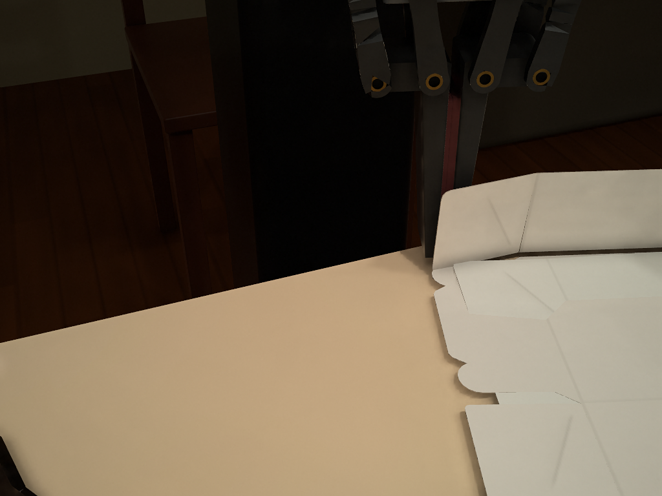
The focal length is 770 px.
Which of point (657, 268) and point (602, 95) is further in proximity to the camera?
point (602, 95)

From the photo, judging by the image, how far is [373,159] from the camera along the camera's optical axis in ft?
2.315

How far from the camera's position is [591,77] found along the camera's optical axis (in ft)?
6.191

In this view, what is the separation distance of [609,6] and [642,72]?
9.11 inches

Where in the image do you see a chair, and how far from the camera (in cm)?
(160, 65), 122.9 cm

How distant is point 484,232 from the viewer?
312 millimetres

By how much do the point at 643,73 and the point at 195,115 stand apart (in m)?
1.314

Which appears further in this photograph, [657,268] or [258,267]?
[258,267]

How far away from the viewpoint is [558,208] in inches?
12.26

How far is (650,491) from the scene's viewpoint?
230mm

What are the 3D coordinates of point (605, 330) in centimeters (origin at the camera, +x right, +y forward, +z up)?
(10.2, 28.8, -3.1)

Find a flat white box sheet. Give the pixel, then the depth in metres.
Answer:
(520, 285), 0.309 metres

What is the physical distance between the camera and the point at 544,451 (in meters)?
0.242

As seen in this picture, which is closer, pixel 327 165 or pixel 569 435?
pixel 569 435

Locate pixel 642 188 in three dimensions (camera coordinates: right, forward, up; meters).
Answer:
(0.124, 0.307, 0.024)

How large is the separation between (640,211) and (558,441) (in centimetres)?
11.6

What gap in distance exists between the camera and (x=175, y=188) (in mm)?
1169

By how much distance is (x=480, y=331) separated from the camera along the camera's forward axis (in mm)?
287
